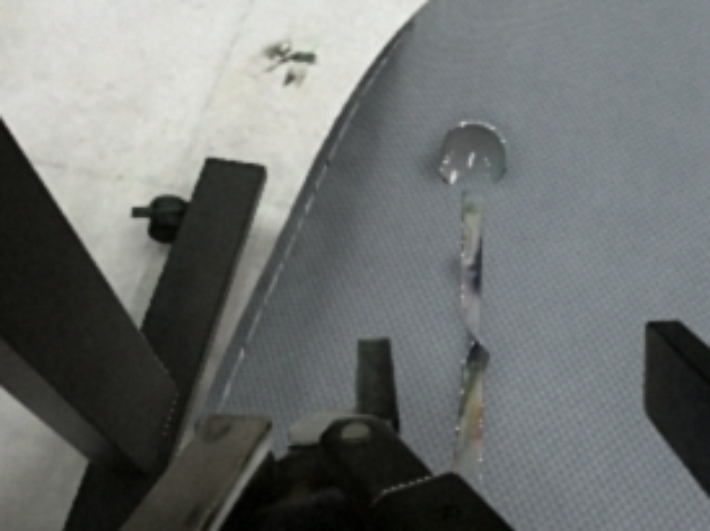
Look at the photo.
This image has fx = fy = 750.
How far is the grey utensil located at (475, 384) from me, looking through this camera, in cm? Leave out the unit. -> 23.0
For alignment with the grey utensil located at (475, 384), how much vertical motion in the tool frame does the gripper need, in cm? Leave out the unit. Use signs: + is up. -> -3.4
